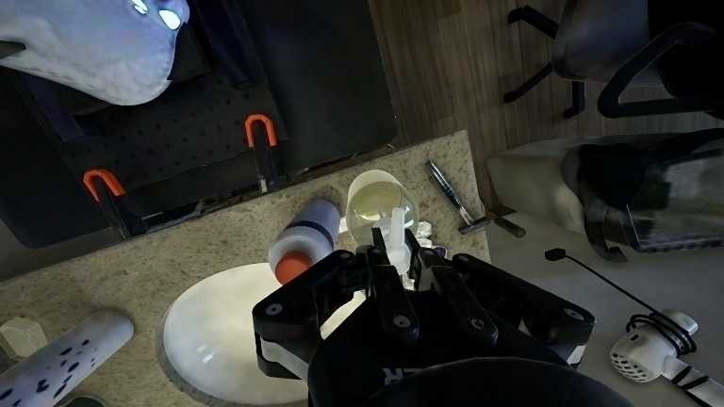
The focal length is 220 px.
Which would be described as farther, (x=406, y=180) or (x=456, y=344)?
(x=406, y=180)

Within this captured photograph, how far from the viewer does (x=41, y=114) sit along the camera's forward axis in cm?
27.9

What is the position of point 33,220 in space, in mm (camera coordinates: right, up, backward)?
(-499, -26, -328)

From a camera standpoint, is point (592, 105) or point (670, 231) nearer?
point (670, 231)

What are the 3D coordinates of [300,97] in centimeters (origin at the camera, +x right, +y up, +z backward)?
(-8.5, 14.6, -29.7)

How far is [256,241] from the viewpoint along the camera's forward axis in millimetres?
353

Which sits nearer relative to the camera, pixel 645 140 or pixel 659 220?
pixel 645 140

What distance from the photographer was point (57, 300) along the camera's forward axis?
368mm

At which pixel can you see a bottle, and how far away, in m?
[323,232], 0.236 m

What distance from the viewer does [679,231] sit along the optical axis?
0.675 metres

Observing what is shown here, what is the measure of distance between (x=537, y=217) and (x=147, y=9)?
1.274 m

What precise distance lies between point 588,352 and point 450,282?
690mm

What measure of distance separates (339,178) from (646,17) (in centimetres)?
110.3

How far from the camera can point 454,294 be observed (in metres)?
0.086

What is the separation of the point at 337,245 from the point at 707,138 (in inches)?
37.14

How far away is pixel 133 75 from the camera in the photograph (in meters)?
0.221

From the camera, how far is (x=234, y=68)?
0.823 ft

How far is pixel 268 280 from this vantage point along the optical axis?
1.715 ft

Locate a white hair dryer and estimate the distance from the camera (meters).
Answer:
[666, 326], 0.430 meters
